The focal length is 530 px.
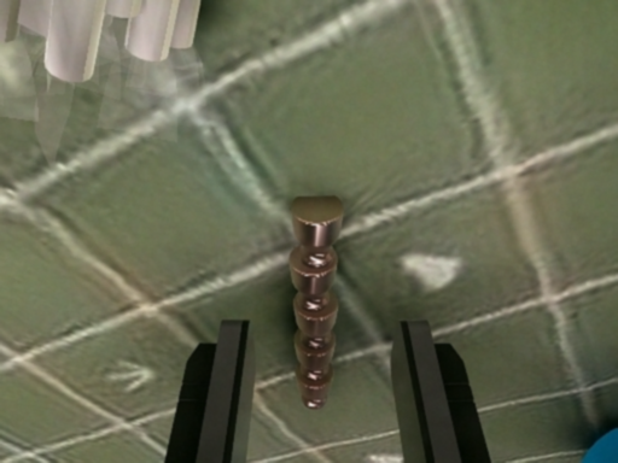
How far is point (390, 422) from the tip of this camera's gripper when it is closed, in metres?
0.071

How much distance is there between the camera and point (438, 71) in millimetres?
95

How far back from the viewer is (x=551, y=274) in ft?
0.447

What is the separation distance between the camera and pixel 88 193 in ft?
0.384

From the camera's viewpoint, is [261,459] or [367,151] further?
[261,459]

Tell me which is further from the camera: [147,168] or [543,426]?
[543,426]

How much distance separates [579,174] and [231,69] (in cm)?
7.7

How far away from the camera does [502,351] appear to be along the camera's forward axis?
0.156 m

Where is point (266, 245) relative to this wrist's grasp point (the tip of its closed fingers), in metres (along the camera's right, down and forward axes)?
(-0.014, -0.028, 0.001)

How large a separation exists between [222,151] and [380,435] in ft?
0.434

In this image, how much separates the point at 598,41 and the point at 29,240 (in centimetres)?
12.8

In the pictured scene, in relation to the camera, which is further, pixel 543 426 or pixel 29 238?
pixel 543 426

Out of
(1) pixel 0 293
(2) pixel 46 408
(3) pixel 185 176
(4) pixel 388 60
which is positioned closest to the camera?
(4) pixel 388 60

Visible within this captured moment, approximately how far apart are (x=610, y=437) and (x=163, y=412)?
0.153 metres

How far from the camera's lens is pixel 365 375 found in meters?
0.167

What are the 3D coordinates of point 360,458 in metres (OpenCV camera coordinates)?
(0.020, 0.089, 0.208)

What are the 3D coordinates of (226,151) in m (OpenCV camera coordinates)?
(-0.017, -0.016, 0.108)

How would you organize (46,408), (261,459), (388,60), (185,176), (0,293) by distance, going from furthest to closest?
1. (261,459)
2. (46,408)
3. (0,293)
4. (185,176)
5. (388,60)

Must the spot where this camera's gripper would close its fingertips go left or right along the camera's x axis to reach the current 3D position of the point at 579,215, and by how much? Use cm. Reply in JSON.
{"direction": "right", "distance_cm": 5.9}

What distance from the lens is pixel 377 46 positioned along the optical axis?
3.61 inches

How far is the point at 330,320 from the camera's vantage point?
13.4cm

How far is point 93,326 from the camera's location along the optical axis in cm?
15.1

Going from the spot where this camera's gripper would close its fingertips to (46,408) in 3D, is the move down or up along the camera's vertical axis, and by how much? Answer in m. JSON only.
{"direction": "down", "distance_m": 0.029}

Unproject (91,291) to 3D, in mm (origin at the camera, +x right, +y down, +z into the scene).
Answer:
(-58, 16, 141)

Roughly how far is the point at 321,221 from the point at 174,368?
0.275ft

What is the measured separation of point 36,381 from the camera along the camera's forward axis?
17.0 centimetres

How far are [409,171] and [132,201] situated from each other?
0.062 meters
